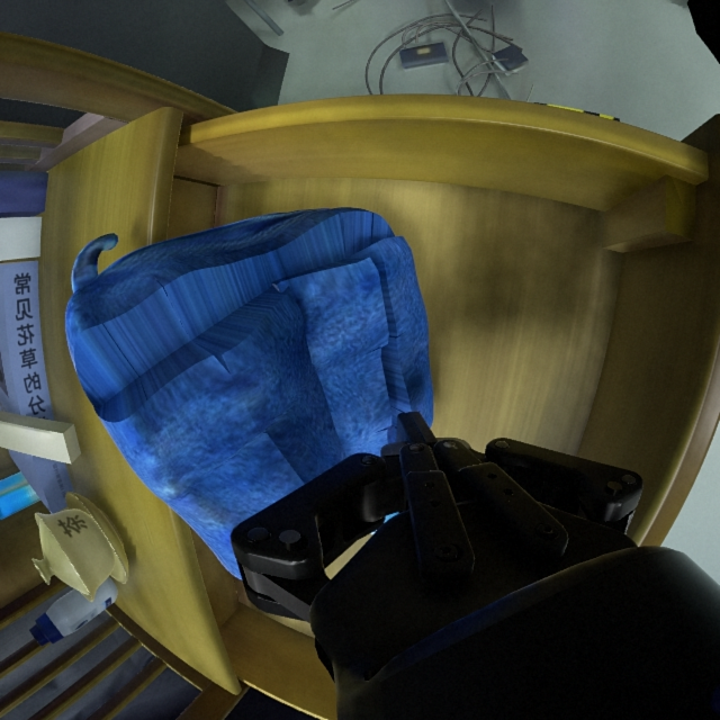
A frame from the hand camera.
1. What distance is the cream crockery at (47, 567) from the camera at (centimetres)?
18.3
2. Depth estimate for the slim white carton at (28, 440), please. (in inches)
8.4
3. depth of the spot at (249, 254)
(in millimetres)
150
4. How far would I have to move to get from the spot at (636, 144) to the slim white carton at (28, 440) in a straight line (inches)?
17.3
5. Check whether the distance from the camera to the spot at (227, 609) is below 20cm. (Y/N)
N
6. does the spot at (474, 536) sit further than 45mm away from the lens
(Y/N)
Y
